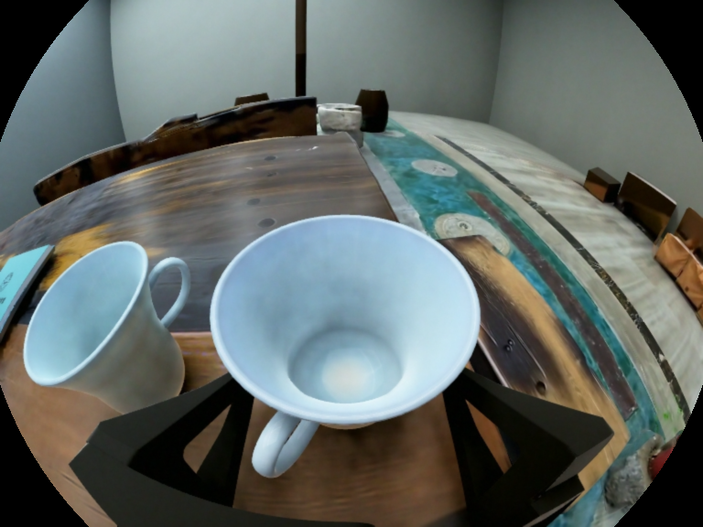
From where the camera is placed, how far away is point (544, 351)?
44.9 cm

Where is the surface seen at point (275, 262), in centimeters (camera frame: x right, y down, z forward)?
(-3.2, -0.1, 10.4)

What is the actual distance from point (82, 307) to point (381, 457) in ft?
0.596

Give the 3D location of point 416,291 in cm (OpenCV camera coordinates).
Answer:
(2.7, 1.2, 10.4)

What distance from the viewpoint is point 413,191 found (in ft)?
6.187

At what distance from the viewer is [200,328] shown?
0.153 m

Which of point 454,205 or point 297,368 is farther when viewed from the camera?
point 454,205

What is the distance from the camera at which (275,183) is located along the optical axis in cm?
31.4

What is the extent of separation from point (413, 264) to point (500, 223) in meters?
1.838

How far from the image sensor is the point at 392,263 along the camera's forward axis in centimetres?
11.2

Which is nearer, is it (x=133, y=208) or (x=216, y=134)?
(x=133, y=208)

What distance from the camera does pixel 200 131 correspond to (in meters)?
0.855

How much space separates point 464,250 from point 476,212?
117.0cm

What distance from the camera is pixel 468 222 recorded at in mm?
1576

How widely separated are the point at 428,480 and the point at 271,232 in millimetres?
135

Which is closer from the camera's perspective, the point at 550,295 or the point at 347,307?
the point at 347,307

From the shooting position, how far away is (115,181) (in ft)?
1.177
